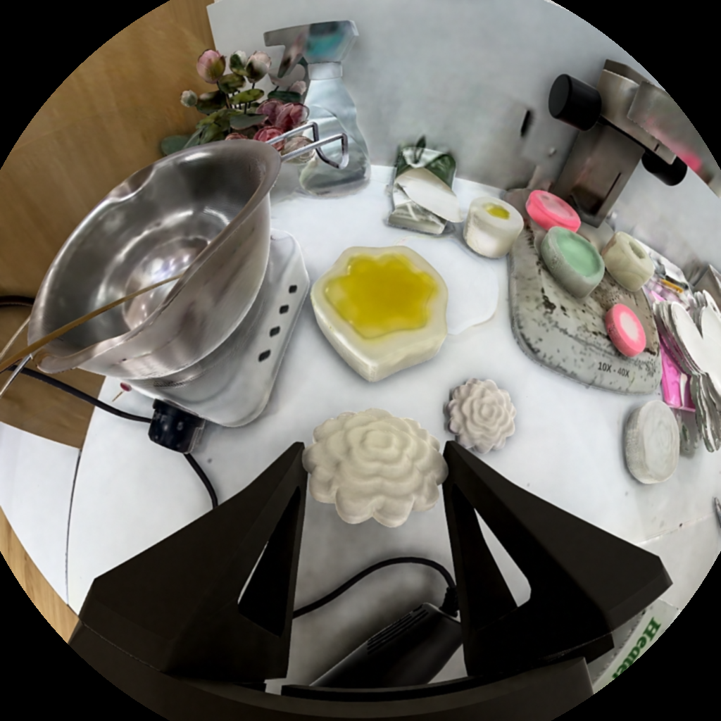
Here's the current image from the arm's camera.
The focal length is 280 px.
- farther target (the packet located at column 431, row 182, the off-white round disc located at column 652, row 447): The packet
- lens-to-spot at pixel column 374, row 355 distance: 151 mm
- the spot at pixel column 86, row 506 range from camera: 132 mm
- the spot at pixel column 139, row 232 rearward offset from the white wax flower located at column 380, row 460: 36 mm
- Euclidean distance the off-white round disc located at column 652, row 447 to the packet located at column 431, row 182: 307 mm
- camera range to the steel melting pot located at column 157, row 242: 126 mm
